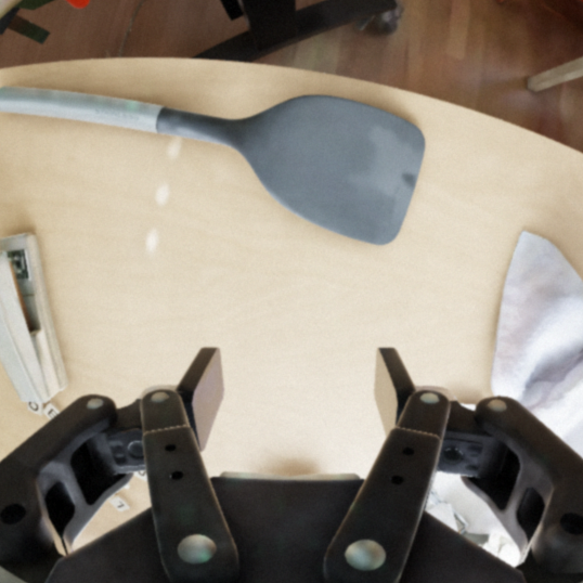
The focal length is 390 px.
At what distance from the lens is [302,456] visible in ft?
1.02

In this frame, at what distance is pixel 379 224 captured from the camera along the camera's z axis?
10.05 inches

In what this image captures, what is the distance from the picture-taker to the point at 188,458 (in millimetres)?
69

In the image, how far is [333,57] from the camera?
34.65 inches

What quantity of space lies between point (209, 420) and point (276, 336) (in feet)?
0.53

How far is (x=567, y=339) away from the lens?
238 millimetres

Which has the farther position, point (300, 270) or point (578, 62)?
point (578, 62)

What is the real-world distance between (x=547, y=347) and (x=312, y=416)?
0.636 feet

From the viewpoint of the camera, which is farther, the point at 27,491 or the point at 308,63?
the point at 308,63

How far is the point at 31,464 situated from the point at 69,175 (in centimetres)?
25.5

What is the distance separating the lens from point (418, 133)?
24.1cm

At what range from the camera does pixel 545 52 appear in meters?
0.83

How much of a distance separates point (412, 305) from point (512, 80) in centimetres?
101.1

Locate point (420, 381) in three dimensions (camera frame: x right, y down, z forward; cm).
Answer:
(10.4, 7.3, 29.2)

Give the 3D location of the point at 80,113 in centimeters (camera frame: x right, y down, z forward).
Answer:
(-14.9, -12.5, 22.4)

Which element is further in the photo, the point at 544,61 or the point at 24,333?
the point at 544,61

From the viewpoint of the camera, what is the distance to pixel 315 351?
0.29 metres
